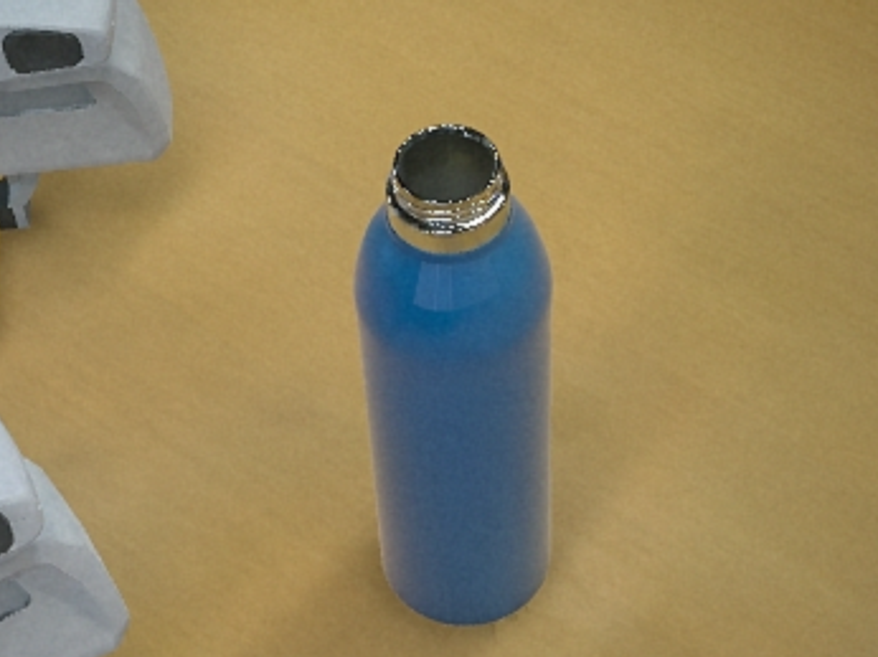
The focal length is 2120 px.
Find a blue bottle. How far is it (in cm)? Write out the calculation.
Pixel: (485, 381)
Edges: (363, 375), (550, 375)
Apparent span = 550 − 363 = 187 px
Physical span ≈ 6.5 cm
Depth = focal length × physical span ÷ apparent span = 2120 × 6.5 ÷ 187 = 73.7 cm
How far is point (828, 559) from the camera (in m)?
0.85
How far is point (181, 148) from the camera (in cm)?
100.3
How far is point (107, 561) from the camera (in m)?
0.87
